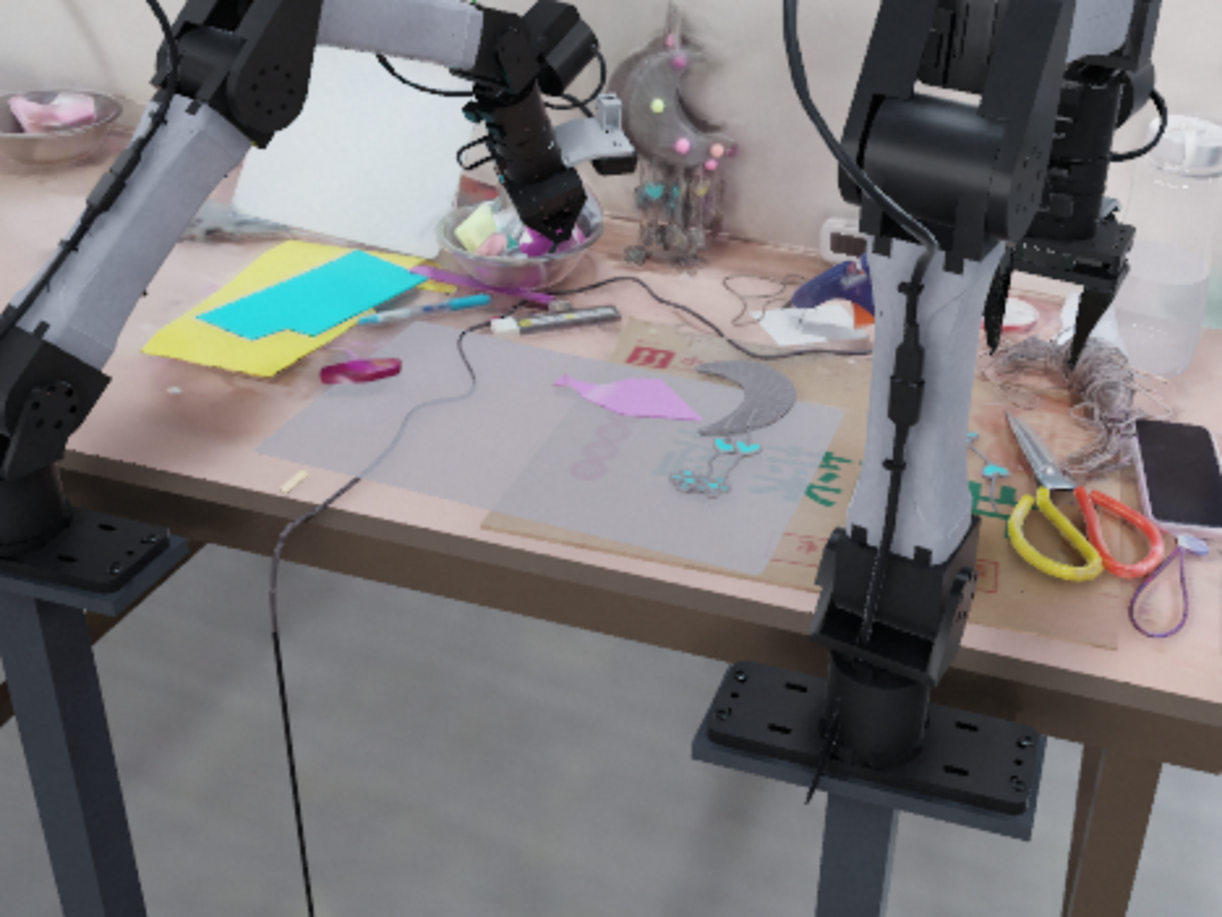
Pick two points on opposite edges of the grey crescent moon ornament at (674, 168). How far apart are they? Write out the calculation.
Real size ≈ 24.8 cm
Edge pixels: (658, 34), (688, 274)
Apparent size = √((688 - 658)² + (274 - 34)²) = 242 px
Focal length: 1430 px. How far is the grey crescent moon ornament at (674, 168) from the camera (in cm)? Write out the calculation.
Distance from the camera = focal length × real size / apparent size = 1430 × 24.8 / 242 = 146.5 cm
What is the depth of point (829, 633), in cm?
85.2
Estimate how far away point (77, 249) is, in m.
0.98
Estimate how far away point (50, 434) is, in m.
0.96
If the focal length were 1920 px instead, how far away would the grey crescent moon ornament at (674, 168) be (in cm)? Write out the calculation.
Distance from the camera = focal length × real size / apparent size = 1920 × 24.8 / 242 = 196.8 cm
